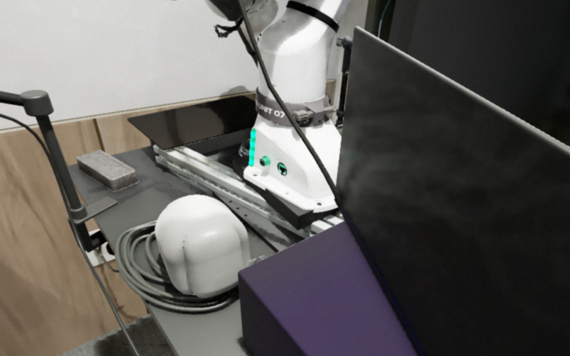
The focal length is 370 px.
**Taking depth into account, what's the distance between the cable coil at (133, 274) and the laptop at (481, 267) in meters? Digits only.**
0.462

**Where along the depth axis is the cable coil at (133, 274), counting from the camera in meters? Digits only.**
0.529

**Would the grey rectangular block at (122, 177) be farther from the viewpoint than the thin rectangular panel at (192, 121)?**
No.

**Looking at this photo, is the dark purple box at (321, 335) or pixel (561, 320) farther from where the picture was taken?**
dark purple box at (321, 335)

